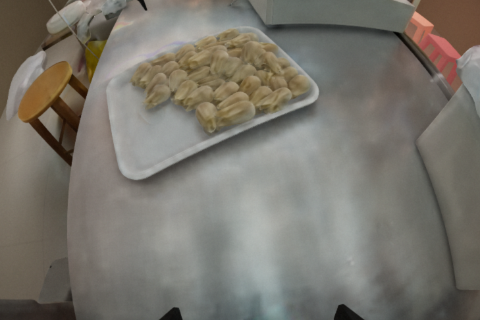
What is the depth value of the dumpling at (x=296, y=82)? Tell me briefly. About 304 millimeters.
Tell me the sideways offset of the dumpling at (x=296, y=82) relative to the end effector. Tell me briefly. Around 62 millimeters right.
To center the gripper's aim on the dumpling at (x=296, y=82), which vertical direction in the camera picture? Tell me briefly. Up in the wrist-cam view.
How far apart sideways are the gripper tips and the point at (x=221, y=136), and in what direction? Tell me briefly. I'd say 43 millimeters left.
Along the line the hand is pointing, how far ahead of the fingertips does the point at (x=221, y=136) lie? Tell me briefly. I'd say 206 millimeters.
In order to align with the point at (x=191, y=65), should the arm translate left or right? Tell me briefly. The point at (x=191, y=65)? left.
